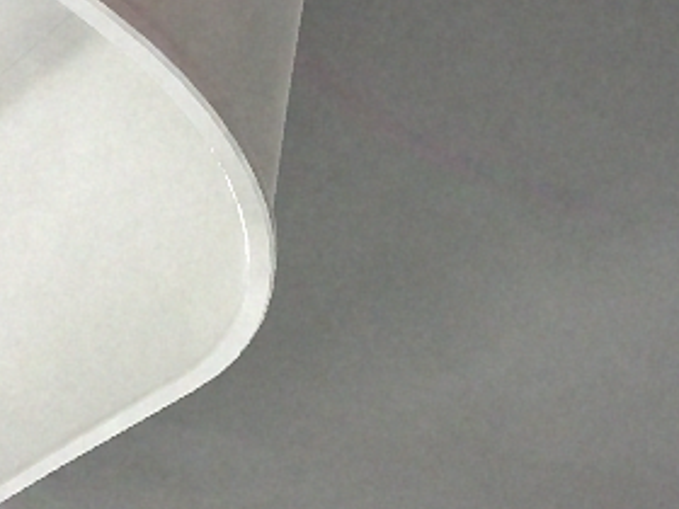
Q: How far does the surface at x=338, y=141 lie from the point of view of this shot?
A: approx. 307 mm
Q: How far does the surface at x=304, y=146 lie from the point of view of this shot?
A: approx. 310 mm
Q: How far does the surface at x=503, y=425 lie from the point of view of this shot?
A: approx. 370 mm
Q: How far does the surface at x=369, y=272 lie from the point of view of this shot?
A: approx. 336 mm
Q: How far does the surface at x=195, y=110 lie from the point of view of this shot?
A: approx. 164 mm
Q: How far does the surface at x=495, y=170 lie from the point of view of this shot?
A: approx. 304 mm
Q: So how far is the surface at x=503, y=425 from the surface at x=338, y=141?
A: approx. 95 mm
